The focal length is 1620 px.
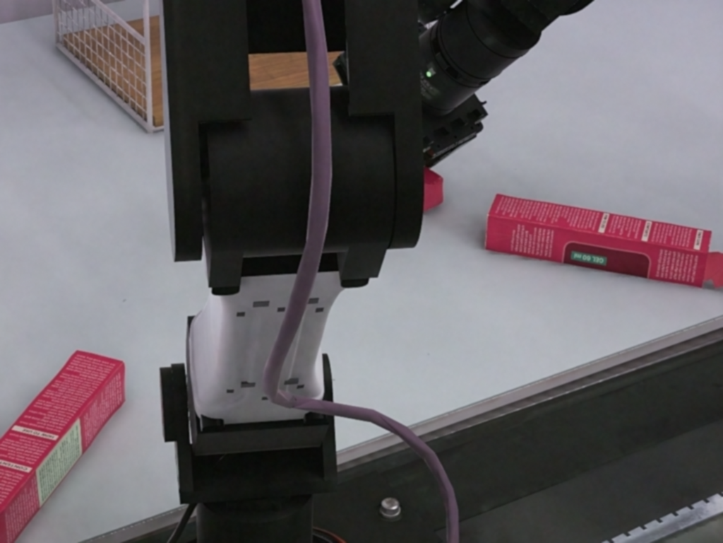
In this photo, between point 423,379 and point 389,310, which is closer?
point 423,379

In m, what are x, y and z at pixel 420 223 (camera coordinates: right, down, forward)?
(0.021, -0.017, 0.591)

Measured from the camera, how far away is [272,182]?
0.574 metres

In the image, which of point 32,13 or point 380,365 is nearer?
point 380,365

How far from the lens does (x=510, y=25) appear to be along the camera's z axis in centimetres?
111.9

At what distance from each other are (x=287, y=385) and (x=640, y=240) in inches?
19.13

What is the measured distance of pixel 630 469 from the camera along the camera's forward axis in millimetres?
991

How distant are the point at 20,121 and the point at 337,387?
0.452 metres

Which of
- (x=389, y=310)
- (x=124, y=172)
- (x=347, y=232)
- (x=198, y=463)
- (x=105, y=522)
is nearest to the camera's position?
(x=347, y=232)

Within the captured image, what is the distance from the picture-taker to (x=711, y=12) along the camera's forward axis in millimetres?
1620

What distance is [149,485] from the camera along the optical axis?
0.971 metres

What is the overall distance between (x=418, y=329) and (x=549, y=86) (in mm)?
417

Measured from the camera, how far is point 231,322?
26.77 inches

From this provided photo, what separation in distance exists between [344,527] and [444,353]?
0.707 ft

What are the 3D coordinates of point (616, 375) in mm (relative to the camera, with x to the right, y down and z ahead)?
(176, 72, 1124)

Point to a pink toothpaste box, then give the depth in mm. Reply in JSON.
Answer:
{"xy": [566, 245], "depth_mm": 1193}

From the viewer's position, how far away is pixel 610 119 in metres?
1.409

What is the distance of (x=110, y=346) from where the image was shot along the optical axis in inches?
42.97
